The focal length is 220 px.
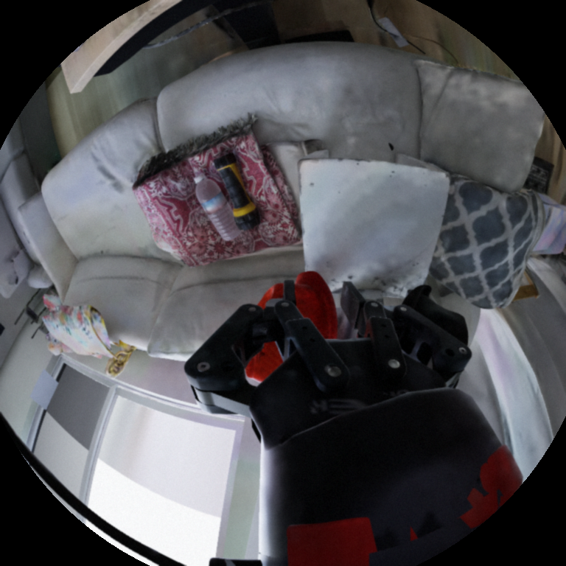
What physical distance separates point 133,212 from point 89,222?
34.6 centimetres

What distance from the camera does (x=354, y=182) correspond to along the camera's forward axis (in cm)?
31.0

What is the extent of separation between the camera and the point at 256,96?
373 mm

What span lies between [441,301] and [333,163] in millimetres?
671

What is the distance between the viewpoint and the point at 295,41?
448mm

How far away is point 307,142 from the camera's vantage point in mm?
463

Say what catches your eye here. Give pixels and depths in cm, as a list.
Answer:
- red patterned cloth (170, 197): 46.7 cm
- clear plastic bottle (213, 197): 48.5 cm

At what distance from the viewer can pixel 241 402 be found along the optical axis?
0.070 m

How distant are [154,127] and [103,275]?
701mm

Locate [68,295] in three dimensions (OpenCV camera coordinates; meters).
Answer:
(-1.188, 0.071, 0.766)

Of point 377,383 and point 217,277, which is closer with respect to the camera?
point 377,383

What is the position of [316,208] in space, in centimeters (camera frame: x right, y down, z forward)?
(5.8, -13.0, 35.7)

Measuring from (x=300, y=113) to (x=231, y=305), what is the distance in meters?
0.535

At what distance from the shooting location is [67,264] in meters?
0.836

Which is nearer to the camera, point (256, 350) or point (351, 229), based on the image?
point (256, 350)

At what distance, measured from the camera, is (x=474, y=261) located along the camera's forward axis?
394mm

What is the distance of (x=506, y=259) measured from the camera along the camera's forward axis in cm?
33.3
